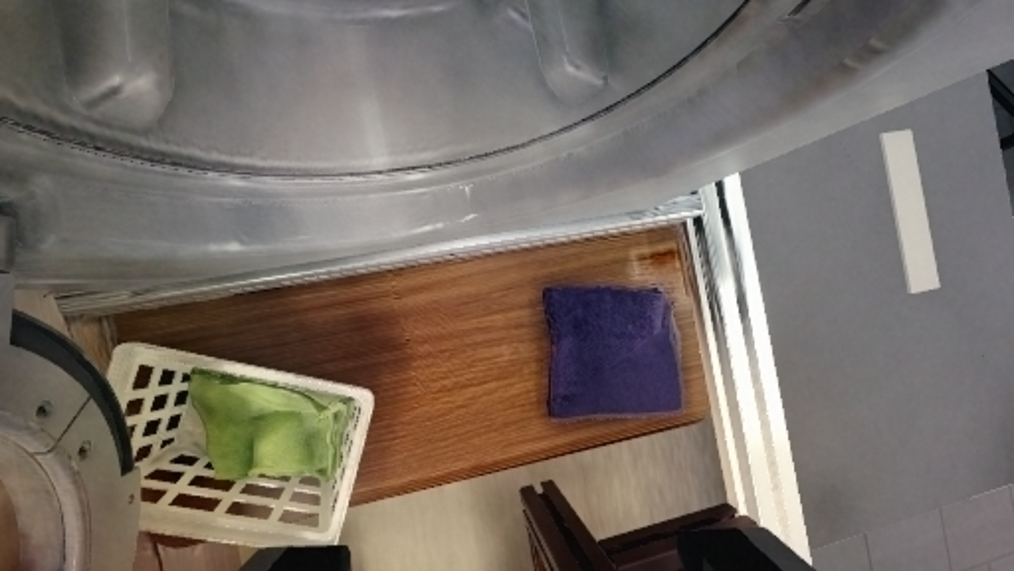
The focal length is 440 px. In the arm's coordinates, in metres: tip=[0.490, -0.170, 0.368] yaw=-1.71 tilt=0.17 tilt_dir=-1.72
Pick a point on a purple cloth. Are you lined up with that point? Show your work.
Purple cloth: pixel (624, 332)
Going straight down, the gripper lands at: (446, 365)
Error right in the image ≈ 0.146 m
Error up in the image ≈ 0.019 m
Image right, in the arm's axes = (cos(yaw), sin(yaw)) = (cos(-1.71), sin(-1.71)) = (-0.139, -0.990)
Image up, in the arm's axes = (-sin(yaw), cos(yaw)) = (0.990, -0.139)
Move = error right × image right + error up × image up = 0.146 × (-0.139, -0.990) + 0.019 × (0.990, -0.139) = (-0.001, -0.147) m
Target = tip + move = (0.490, -0.170) + (-0.001, -0.147) = (0.489, -0.317) m
Length of the move = √((-0.001)² + (-0.147)²) = 0.147 m
Lined up (within 0.02 m)? 0.147 ≥ 0.02, so no
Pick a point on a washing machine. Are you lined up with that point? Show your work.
Washing machine: pixel (680, 145)
Going straight down, the gripper lands at: (446, 365)
Error right in the image ≈ 0.100 m
Error up in the image ≈ 0.116 m
Image right, in the arm's axes = (cos(yaw), sin(yaw)) = (cos(-1.71), sin(-1.71)) = (-0.139, -0.990)
Image up, in the arm's axes = (-sin(yaw), cos(yaw)) = (0.990, -0.139)
Move = error right × image right + error up × image up = 0.100 × (-0.139, -0.990) + 0.116 × (0.990, -0.139) = (0.101, -0.115) m
Target = tip + move = (0.490, -0.170) + (0.101, -0.115) = (0.591, -0.285) m
Length of the move = √(0.101² + (-0.115)²) = 0.153 m
Lined up (within 0.02 m)? 0.153 ≥ 0.02, so no
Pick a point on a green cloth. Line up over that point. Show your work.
Green cloth: pixel (230, 419)
Going straight down, the gripper lands at: (446, 365)
Error right in the image ≈ -0.150 m
Error up in the image ≈ -0.026 m
Image right, in the arm's axes = (cos(yaw), sin(yaw)) = (cos(-1.71), sin(-1.71)) = (-0.139, -0.990)
Image up, in the arm's axes = (-sin(yaw), cos(yaw)) = (0.990, -0.139)
Move = error right × image right + error up × image up = -0.150 × (-0.139, -0.990) + (-0.026) × (0.990, -0.139) = (-0.005, 0.152) m
Target = tip + move = (0.490, -0.170) + (-0.005, 0.152) = (0.485, -0.018) m
Length of the move = √((-0.005)² + 0.152²) = 0.152 m
Lined up before moving (within 0.02 m)? 0.152 ≥ 0.02, so no
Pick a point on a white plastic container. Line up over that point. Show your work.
White plastic container: pixel (125, 363)
Going straight down, the gripper lands at: (446, 365)
Error right in the image ≈ -0.189 m
Error up in the image ≈ 0.020 m
Image right, in the arm's axes = (cos(yaw), sin(yaw)) = (cos(-1.71), sin(-1.71)) = (-0.139, -0.990)
Image up, in the arm's axes = (-sin(yaw), cos(yaw)) = (0.990, -0.139)
Move = error right × image right + error up × image up = -0.189 × (-0.139, -0.990) + 0.020 × (0.990, -0.139) = (0.046, 0.184) m
Target = tip + move = (0.490, -0.170) + (0.046, 0.184) = (0.536, 0.014) m
Length of the move = √(0.046² + 0.184²) = 0.190 m
Lined up before moving (within 0.02 m)? 0.190 ≥ 0.02, so no
